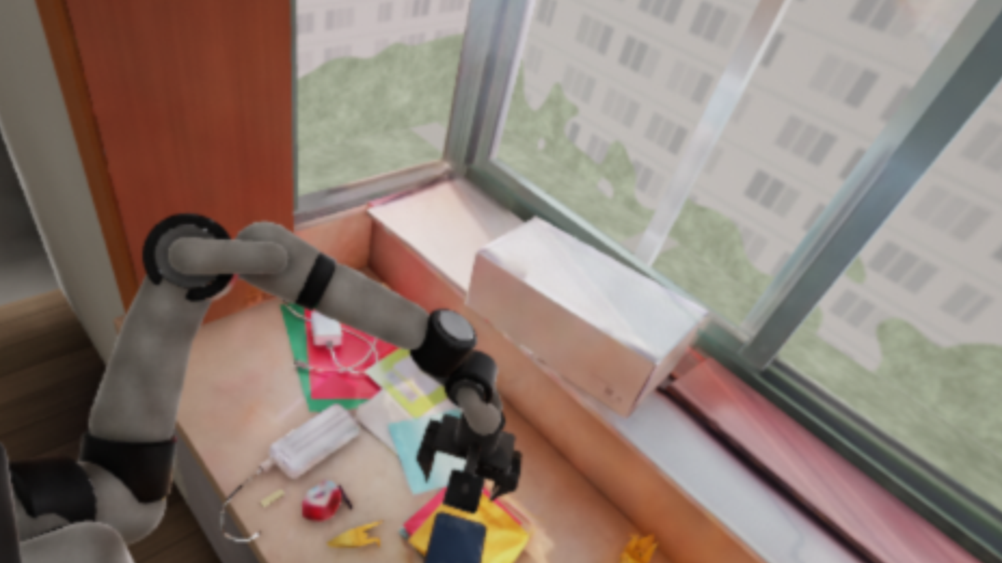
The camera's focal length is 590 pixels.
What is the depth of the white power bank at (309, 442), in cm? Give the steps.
Real size ≈ 15.3 cm
Endpoints: (278, 465), (351, 414)
Size in pixels = √((351 - 278)² + (465 - 414)²) = 89 px
Depth = focal length × real size / size in pixels = 590 × 15.3 / 89 = 101.4 cm
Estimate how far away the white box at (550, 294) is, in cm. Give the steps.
Real size ≈ 37.5 cm
Endpoints: (478, 250), (673, 370)
Size in pixels = √((673 - 478)² + (370 - 250)²) = 229 px
Depth = focal length × real size / size in pixels = 590 × 37.5 / 229 = 96.6 cm
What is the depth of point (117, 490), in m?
0.56
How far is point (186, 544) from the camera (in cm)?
163.9
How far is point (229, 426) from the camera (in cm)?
103.7
